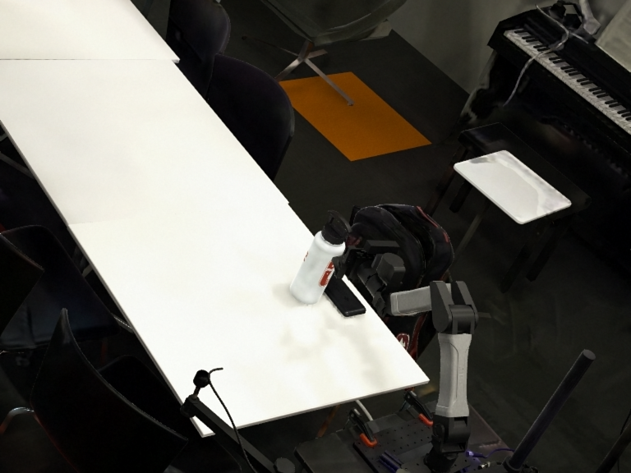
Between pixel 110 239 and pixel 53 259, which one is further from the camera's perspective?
pixel 53 259

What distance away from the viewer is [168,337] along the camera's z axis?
317.2cm

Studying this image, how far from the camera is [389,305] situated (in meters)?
3.121

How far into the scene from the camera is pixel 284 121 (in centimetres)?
420.4

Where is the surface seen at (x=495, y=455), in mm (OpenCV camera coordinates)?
(457, 557, 3173)

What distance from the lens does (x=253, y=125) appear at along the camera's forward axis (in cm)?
434.8

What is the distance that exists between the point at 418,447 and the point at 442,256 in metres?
0.775

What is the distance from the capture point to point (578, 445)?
4.703 meters

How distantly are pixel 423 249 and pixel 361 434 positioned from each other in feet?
2.675

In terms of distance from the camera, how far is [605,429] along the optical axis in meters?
4.847

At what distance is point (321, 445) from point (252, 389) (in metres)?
0.280

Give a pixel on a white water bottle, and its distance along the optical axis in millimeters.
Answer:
(301,290), 3475 millimeters

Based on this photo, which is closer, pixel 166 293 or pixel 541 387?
pixel 166 293

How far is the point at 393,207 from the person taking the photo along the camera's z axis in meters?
3.718

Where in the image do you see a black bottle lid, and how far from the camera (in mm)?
(329, 229), 3391 mm

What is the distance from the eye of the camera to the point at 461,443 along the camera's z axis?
296.9cm

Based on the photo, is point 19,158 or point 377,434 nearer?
point 377,434

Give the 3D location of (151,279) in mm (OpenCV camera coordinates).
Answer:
(-437, 115, 3324)

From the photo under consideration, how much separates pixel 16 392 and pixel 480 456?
5.035ft
